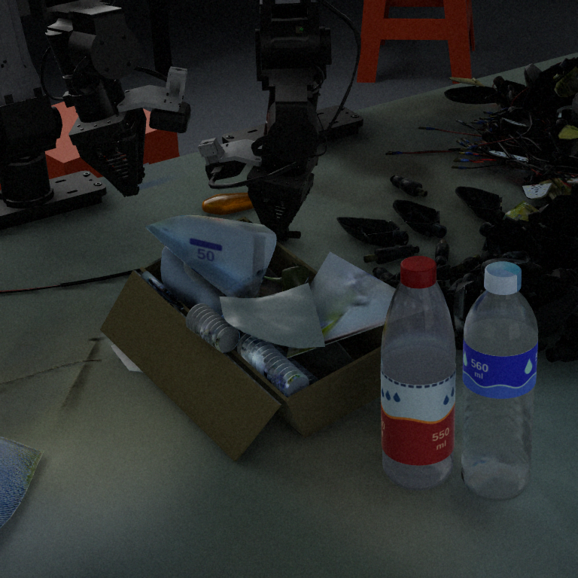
[INFO] depth to the clear water bottle located at <497, 340>: 3.9 ft
[INFO] the thin grey sheet located at <294, 317> depth from viewpoint: 4.4 ft
[INFO] the thin grey sheet located at <294, 317> to the clear water bottle located at <497, 340> dist: 0.8 ft
[INFO] farther target (point <56, 396>, point <415, 224>): point <415, 224>
[INFO] est. distance point <84, 339> to point <83, 386>: 0.3 ft
